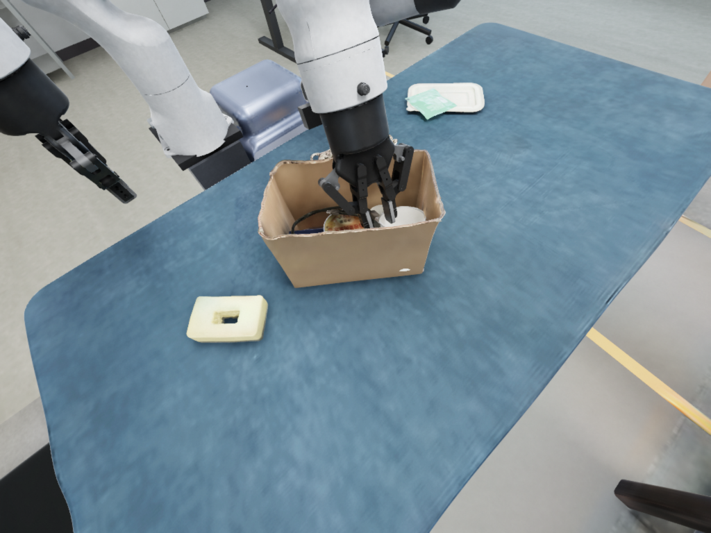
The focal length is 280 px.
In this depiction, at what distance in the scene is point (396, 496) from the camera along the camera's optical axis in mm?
348

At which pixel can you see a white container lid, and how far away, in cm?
(465, 98), 71.9 cm

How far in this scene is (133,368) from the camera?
456 millimetres

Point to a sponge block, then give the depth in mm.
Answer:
(221, 309), 454 mm

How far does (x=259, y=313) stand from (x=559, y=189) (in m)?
0.60

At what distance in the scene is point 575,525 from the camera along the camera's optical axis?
86.4cm

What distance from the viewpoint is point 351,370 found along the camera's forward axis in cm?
42.5

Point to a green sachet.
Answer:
[432, 105]

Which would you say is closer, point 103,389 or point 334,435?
point 334,435

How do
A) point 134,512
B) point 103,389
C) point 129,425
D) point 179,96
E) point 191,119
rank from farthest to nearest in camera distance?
point 191,119 → point 179,96 → point 103,389 → point 129,425 → point 134,512

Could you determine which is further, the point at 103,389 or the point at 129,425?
the point at 103,389

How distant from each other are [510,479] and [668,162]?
0.98 meters

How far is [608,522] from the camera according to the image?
86.0 cm

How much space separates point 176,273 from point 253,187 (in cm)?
23.8

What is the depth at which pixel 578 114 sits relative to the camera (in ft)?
2.15

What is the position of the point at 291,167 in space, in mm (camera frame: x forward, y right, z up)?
(431, -96, 150)

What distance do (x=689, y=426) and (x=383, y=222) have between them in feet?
4.37

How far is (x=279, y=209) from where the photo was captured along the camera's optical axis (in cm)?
44.5

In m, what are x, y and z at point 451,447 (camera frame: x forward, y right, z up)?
(0.367, 0.124, -0.234)

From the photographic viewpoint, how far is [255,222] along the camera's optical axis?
583mm
